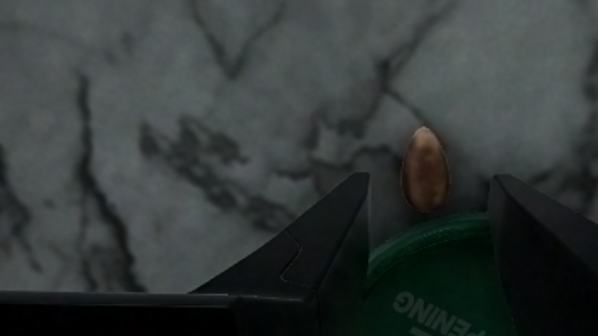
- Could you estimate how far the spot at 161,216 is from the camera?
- around 13.7 centimetres
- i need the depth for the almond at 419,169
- around 11.3 centimetres
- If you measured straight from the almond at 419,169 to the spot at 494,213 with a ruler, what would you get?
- around 2.3 centimetres
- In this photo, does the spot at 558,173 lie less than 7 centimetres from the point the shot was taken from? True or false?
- false
